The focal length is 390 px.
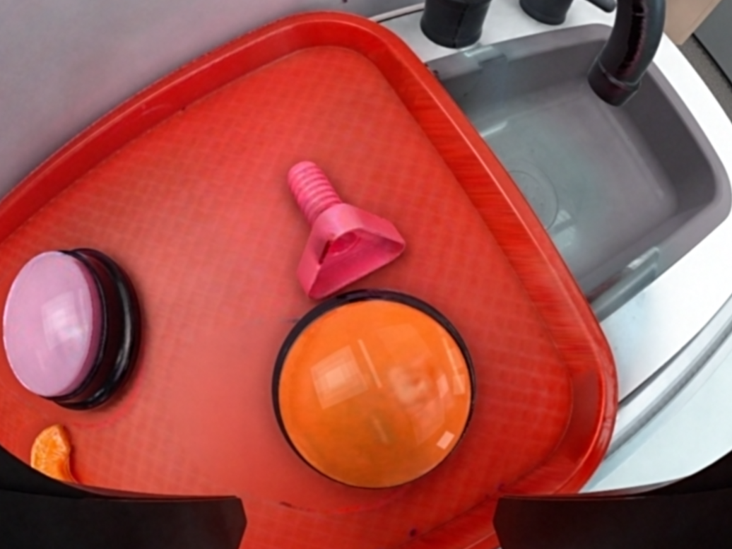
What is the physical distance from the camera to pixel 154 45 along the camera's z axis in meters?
0.166

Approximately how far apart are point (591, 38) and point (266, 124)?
0.795 ft

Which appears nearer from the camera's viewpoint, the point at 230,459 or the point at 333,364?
the point at 333,364

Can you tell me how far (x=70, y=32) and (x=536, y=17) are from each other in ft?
0.961

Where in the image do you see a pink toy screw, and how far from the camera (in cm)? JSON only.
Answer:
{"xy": [339, 239], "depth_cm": 17.2}

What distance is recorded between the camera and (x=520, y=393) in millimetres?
166

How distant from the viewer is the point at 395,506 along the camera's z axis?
15.6cm

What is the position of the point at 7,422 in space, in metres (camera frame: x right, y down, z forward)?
(-0.229, 0.095, 0.160)

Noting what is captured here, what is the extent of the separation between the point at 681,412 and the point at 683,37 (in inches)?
12.26

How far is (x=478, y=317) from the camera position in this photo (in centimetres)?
17.4

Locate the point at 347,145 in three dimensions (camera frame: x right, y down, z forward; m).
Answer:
(-0.009, -0.066, 0.192)

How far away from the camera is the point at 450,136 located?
182 mm

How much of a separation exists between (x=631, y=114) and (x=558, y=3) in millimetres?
115

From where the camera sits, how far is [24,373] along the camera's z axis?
132 mm

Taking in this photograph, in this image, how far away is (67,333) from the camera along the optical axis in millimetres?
135

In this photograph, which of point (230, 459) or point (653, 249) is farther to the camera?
point (653, 249)

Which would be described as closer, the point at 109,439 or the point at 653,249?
the point at 109,439

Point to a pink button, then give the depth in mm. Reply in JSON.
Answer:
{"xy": [46, 314], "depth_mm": 134}

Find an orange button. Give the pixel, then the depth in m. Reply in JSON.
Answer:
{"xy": [401, 404], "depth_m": 0.127}

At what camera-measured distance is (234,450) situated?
0.530 feet
